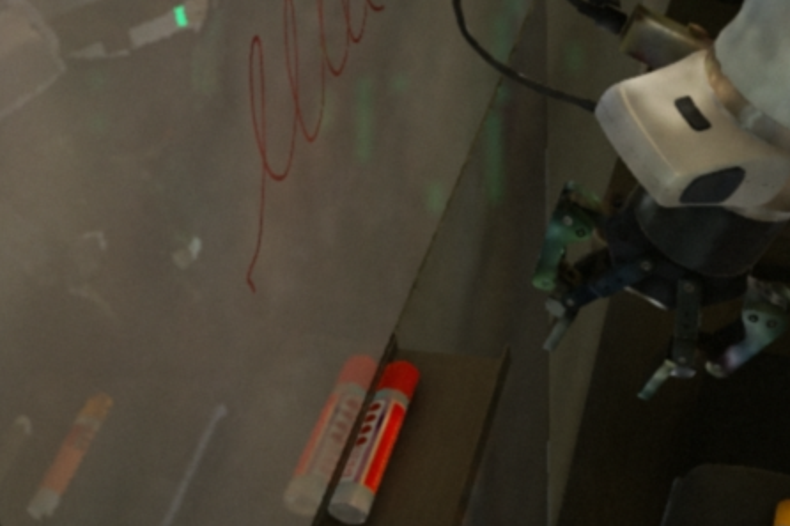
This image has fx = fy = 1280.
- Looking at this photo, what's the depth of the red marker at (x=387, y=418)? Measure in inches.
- 31.2 in.
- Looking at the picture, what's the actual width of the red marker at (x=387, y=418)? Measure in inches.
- 0.9 in.
